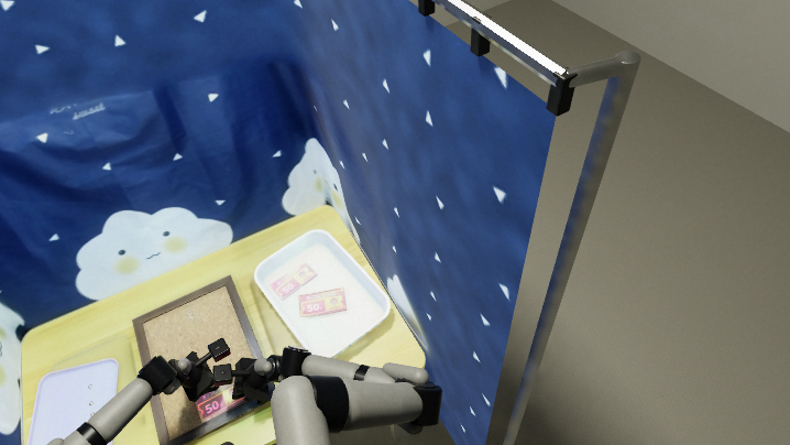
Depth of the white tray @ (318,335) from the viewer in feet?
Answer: Approximately 4.6 ft
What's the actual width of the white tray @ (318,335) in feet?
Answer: Approximately 0.8 ft
